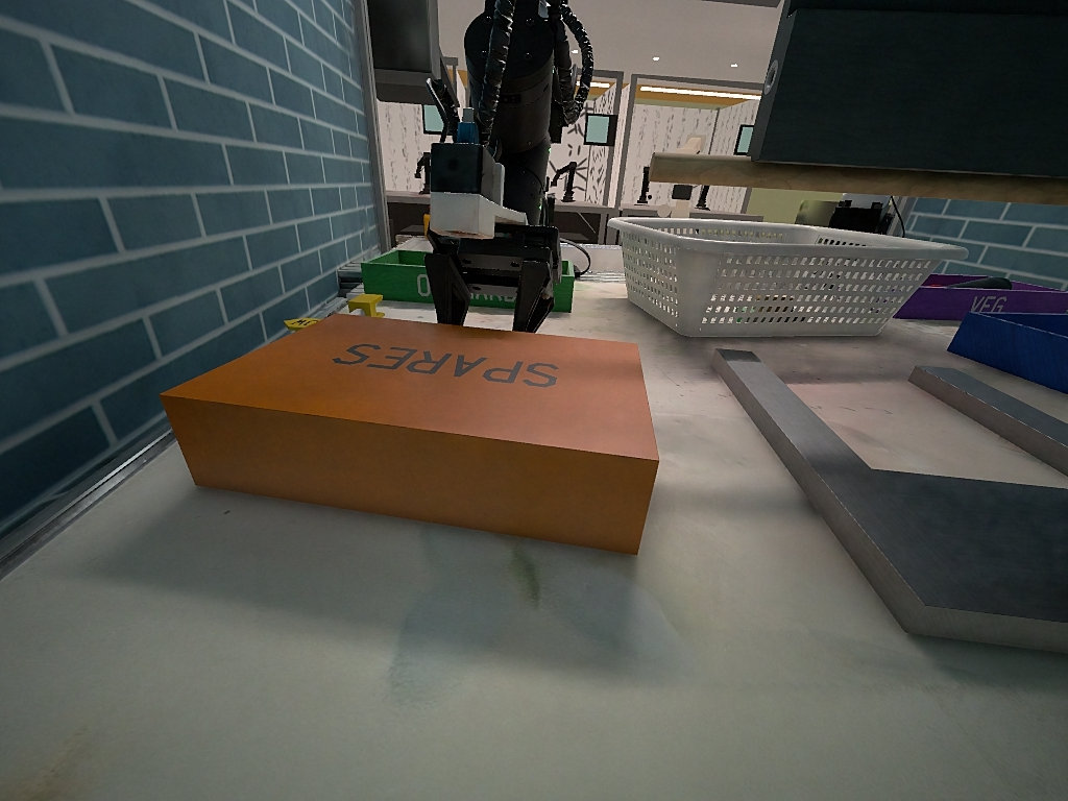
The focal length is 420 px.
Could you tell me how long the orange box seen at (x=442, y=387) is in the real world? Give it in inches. I'd put the orange box seen at (x=442, y=387) at 8.7 inches.
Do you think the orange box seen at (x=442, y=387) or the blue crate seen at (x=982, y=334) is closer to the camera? The orange box is the nearer one.
